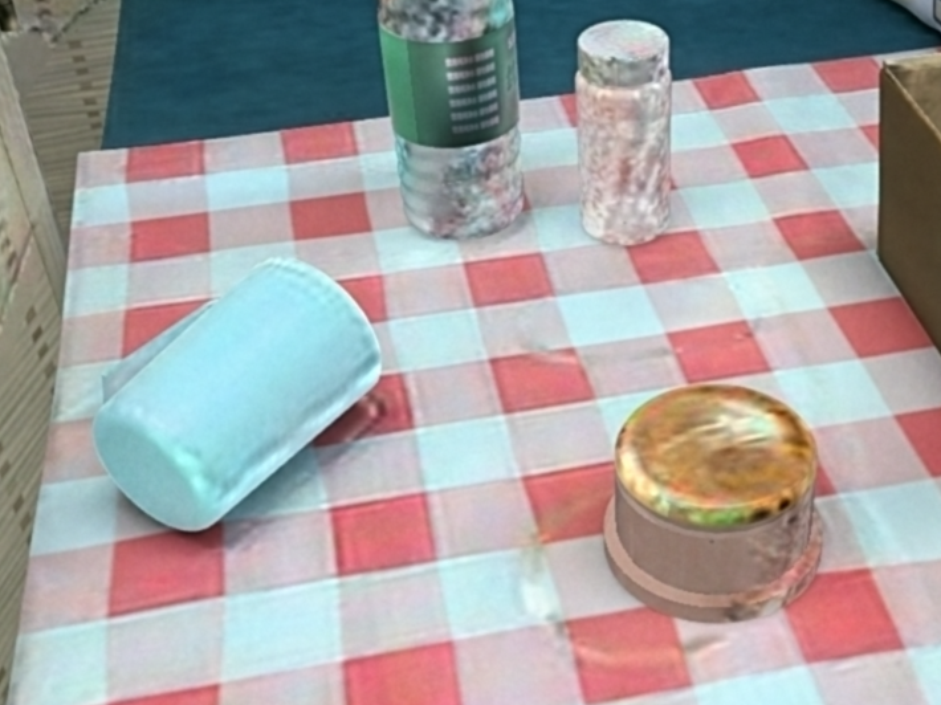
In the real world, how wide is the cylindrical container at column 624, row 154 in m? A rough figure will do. My estimate is 0.05 m.
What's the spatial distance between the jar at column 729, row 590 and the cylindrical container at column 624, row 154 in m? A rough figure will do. They're about 0.25 m apart.
